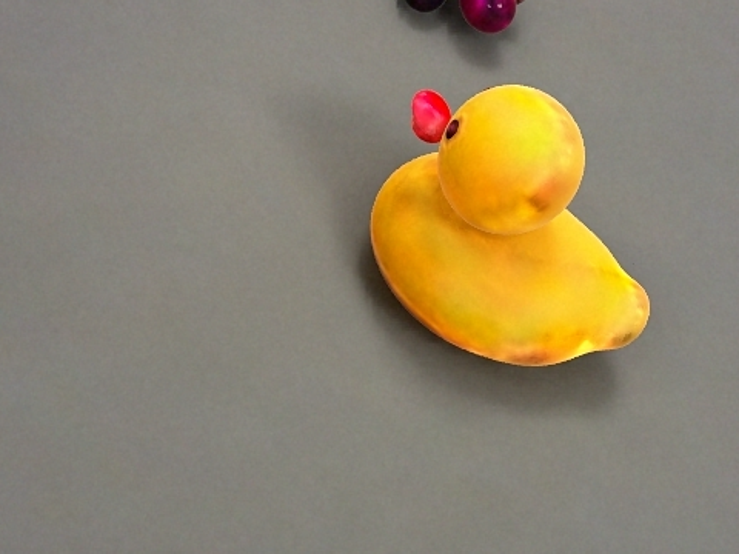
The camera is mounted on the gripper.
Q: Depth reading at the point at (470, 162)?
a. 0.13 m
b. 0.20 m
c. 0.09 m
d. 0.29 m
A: d. 0.29 m
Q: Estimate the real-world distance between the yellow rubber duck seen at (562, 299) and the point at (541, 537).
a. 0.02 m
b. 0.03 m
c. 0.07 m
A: c. 0.07 m
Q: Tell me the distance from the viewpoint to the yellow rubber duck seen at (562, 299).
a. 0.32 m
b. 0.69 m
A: a. 0.32 m
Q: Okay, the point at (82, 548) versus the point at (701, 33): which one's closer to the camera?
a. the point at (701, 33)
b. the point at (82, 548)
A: b. the point at (82, 548)
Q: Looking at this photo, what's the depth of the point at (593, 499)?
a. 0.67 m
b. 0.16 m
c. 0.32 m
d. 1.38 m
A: c. 0.32 m
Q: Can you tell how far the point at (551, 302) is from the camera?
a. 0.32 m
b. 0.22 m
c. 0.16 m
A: a. 0.32 m
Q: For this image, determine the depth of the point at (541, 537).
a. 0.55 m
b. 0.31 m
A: b. 0.31 m
